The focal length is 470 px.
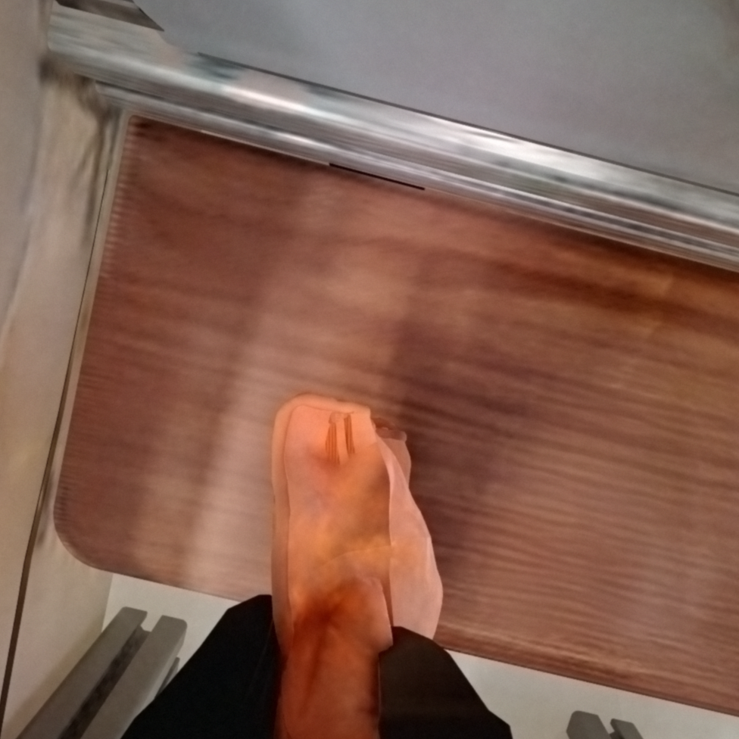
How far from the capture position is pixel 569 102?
0.105m

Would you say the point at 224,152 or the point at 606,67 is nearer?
the point at 606,67

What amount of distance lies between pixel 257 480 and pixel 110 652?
14.6cm

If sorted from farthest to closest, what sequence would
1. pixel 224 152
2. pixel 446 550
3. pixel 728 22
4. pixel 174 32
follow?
pixel 446 550 > pixel 224 152 > pixel 174 32 > pixel 728 22

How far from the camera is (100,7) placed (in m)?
0.113

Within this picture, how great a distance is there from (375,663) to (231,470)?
0.112 m

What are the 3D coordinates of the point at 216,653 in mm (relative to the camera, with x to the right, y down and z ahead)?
(-27, 49, 82)

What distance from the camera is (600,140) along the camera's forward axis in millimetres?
119

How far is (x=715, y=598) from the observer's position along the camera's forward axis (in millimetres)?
189

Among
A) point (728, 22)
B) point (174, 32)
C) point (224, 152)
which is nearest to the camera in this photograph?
point (728, 22)

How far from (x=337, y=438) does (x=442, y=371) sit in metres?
0.081

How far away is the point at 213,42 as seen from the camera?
11.7 cm

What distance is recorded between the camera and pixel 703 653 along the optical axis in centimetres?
19.2

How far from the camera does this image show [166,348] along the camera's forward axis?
0.571 ft

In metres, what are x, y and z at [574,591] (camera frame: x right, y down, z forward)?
(0.082, 0.088, 0.188)

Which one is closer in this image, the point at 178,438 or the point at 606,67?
the point at 606,67

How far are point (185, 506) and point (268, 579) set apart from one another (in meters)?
0.044

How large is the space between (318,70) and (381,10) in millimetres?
34

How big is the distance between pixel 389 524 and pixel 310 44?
0.110m

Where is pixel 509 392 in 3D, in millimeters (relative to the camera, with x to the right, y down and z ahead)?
(53, 9, 178)

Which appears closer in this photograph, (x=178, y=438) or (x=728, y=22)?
(x=728, y=22)

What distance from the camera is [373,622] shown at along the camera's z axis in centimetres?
8.7

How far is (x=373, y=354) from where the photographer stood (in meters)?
0.175
